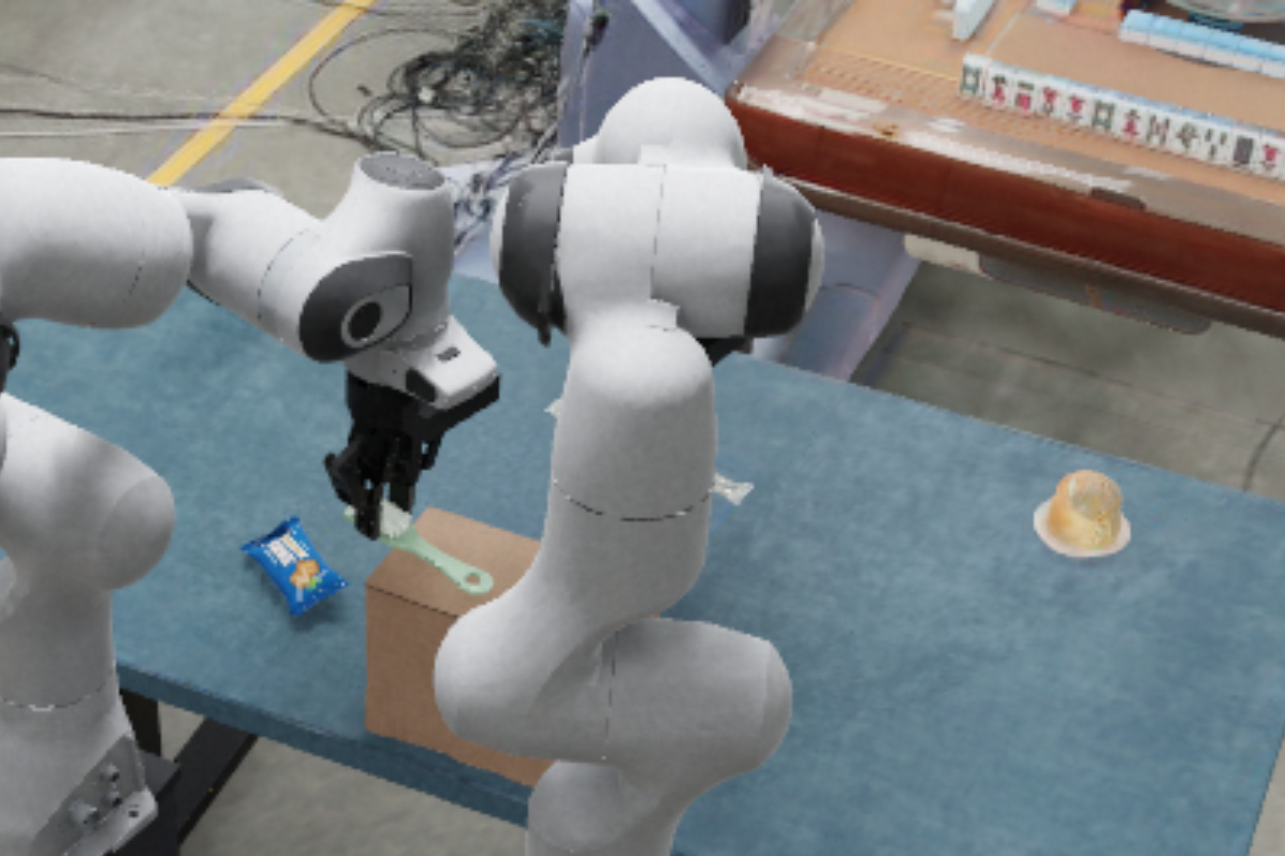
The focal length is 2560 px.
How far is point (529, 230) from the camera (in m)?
1.660
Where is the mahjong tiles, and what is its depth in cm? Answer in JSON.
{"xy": [1161, 33], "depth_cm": 324.5}
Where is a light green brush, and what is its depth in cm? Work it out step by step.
Position in the image: (394, 526)
Edge pixels: (383, 520), (492, 585)
Size in pixels = √((492 − 383)² + (585 − 520)²) = 127 px
Real size ≈ 11.3 cm
Distance = focal length × real size / size in pixels = 2560 × 11.3 / 127 = 227.8 cm
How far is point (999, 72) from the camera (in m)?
3.105
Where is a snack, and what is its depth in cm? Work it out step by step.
Position in the image: (1086, 500)
Edge pixels: (1035, 527), (1120, 506)
Size in pixels = √((1120 − 1035)² + (527 − 506)²) = 88 px
Real size ≈ 8.7 cm
Distance = focal length × real size / size in pixels = 2560 × 8.7 / 88 = 253.1 cm
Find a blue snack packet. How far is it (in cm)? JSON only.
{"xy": [304, 574], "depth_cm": 238.9}
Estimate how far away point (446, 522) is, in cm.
226.3
